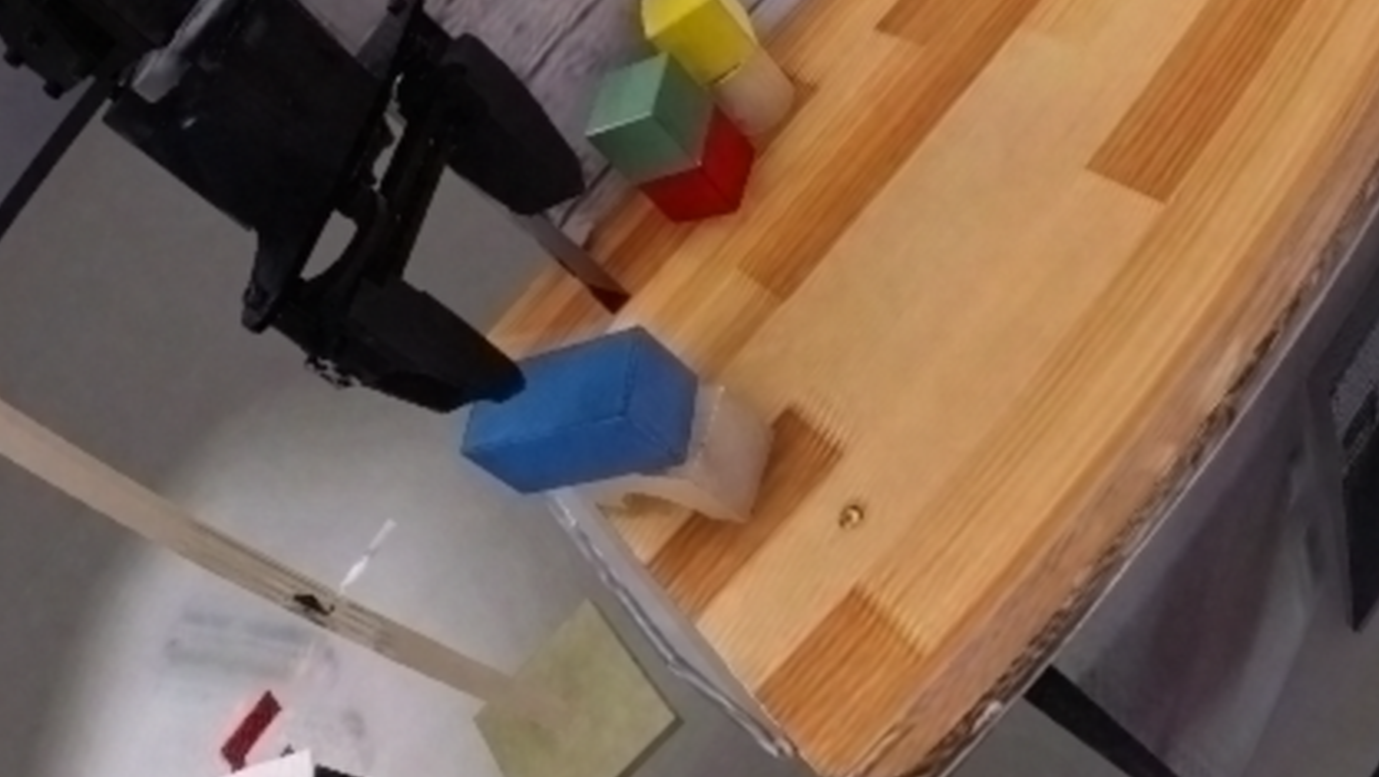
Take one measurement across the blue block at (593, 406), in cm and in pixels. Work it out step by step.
True span: about 6.7 cm
Edge pixels: (466, 431), (697, 387)
Span in pixels = sqrt((697 - 466)^2 + (431 - 387)^2) = 235 px
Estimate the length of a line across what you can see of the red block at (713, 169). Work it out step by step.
True span: about 4.0 cm
Edge pixels: (668, 216), (744, 138)
Span in pixels = sqrt((744 - 668)^2 + (216 - 138)^2) = 109 px
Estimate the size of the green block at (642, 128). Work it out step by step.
True span: about 4.0 cm
Edge pixels: (610, 161), (693, 78)
Span in pixels = sqrt((693 - 610)^2 + (161 - 78)^2) = 117 px
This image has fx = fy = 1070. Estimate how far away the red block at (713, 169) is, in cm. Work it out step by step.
Depth = focal length * true span / span in pixels = 1070 * 4.0 / 109 = 39.3 cm
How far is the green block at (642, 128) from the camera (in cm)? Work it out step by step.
Depth = focal length * true span / span in pixels = 1070 * 4.0 / 117 = 36.6 cm
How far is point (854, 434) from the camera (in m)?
0.29
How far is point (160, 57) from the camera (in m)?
0.20
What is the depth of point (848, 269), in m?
0.33
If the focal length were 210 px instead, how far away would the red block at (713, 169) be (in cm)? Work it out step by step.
Depth = focal length * true span / span in pixels = 210 * 4.0 / 109 = 7.7 cm
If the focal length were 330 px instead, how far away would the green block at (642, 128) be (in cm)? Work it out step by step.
Depth = focal length * true span / span in pixels = 330 * 4.0 / 117 = 11.3 cm
